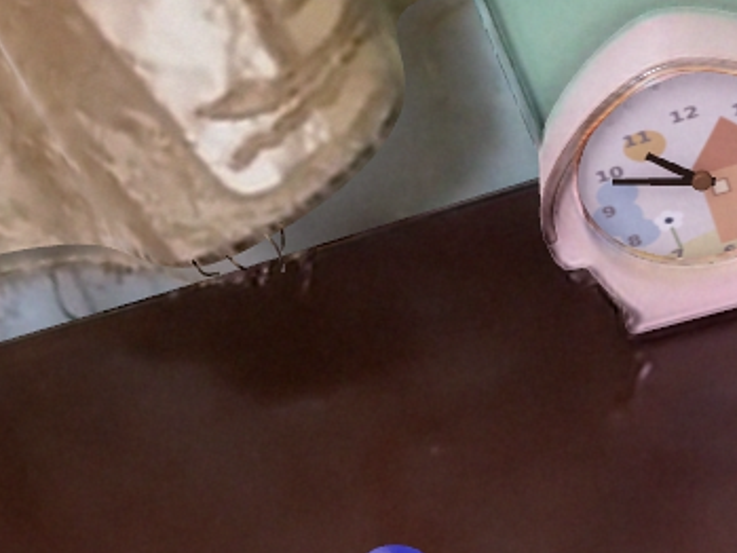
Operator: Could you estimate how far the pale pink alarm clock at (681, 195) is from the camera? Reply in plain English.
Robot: Estimated at 0.531 m.
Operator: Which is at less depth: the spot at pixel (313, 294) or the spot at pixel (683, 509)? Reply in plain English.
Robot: I'd say the spot at pixel (683, 509).
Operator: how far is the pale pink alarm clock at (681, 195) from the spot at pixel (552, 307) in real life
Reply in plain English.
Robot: About 0.087 m apart.
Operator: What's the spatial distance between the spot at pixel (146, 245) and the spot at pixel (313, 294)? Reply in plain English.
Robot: Around 0.076 m, point to point.
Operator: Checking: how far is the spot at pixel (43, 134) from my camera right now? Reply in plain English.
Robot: Depth: 0.636 m.
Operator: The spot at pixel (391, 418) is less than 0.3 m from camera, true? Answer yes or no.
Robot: no
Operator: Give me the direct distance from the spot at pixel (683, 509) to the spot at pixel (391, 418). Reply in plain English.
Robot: It comes to 0.129 m.
